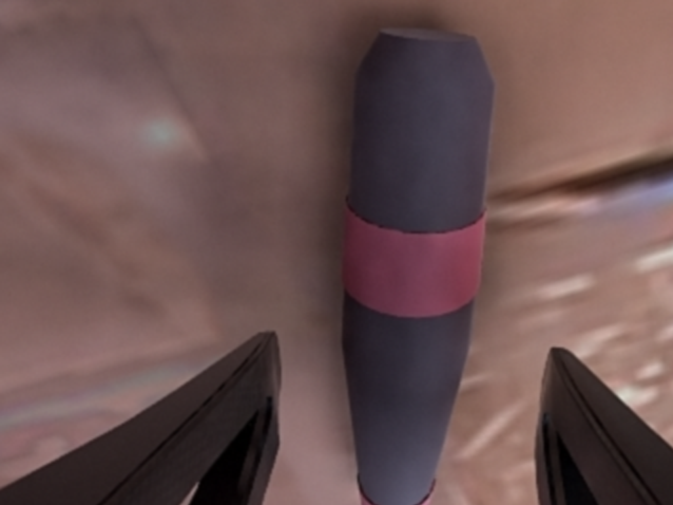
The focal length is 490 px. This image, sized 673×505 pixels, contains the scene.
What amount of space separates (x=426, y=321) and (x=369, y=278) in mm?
13

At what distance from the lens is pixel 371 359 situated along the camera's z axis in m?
0.096

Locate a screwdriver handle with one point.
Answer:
(411,224)

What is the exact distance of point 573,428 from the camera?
2.88 inches

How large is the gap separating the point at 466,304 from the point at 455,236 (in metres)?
0.017

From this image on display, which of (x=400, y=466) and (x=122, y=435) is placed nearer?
(x=122, y=435)

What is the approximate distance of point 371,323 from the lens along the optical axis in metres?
0.092

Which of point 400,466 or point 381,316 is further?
point 400,466

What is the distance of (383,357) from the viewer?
9.5 centimetres

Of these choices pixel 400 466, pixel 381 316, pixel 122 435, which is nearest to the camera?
pixel 122 435

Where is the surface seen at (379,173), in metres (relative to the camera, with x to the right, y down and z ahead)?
(0.009, -0.013, 0.078)

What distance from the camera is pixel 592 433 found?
65 mm

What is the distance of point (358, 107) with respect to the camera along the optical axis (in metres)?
0.078

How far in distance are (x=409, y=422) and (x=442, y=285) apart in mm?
34

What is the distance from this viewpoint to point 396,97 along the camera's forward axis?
0.232 ft

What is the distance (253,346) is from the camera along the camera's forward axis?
96 millimetres

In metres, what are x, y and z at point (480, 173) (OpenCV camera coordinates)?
(0.026, -0.014, 0.078)
